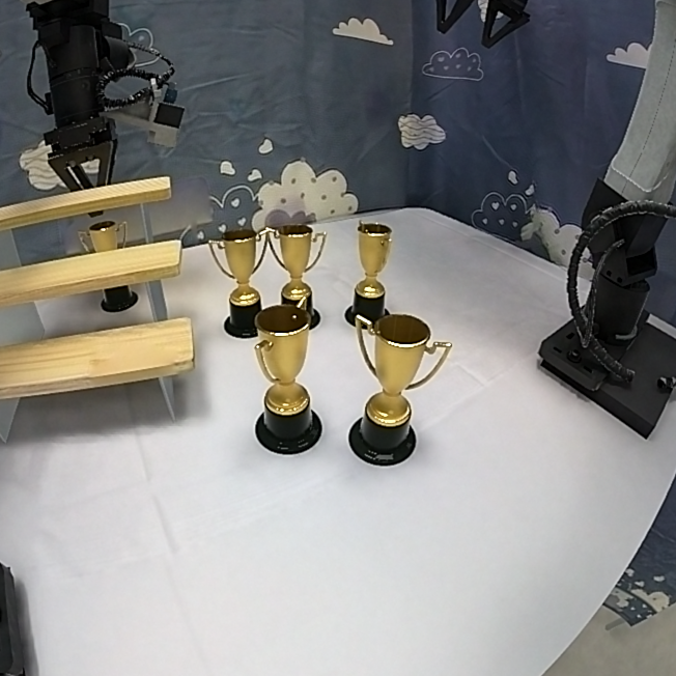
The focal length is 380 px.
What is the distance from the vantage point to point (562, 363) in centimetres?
29.4

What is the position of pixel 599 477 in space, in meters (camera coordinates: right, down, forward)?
(0.191, 0.110, 0.222)

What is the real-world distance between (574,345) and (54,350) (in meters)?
0.441

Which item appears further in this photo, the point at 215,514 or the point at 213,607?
the point at 215,514

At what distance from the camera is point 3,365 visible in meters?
0.206

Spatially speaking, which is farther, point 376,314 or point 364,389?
point 376,314

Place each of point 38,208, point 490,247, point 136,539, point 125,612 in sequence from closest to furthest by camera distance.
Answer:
1. point 125,612
2. point 136,539
3. point 38,208
4. point 490,247

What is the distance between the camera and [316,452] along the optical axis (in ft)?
0.824

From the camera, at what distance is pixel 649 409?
0.815ft

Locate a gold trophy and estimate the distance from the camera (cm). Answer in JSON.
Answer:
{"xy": [404, 347], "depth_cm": 19.4}

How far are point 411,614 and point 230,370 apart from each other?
0.232 m

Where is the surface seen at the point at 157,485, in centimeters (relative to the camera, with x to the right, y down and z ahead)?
(-11.4, 10.1, 21.5)

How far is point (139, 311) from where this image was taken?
1.232 feet

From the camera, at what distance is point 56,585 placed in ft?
0.468

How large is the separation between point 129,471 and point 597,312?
1.372ft

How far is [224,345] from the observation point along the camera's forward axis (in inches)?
13.37

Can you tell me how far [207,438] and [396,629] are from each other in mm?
176

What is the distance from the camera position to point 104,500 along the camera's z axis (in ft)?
0.648
